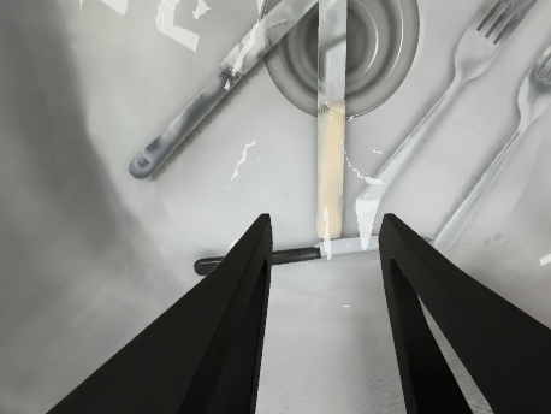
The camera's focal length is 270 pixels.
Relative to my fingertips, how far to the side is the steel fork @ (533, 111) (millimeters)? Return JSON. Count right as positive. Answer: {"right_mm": 139}
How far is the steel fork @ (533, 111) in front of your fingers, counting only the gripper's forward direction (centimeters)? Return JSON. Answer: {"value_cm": 10.1}
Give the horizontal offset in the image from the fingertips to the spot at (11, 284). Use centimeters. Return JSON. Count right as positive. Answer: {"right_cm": -16.9}
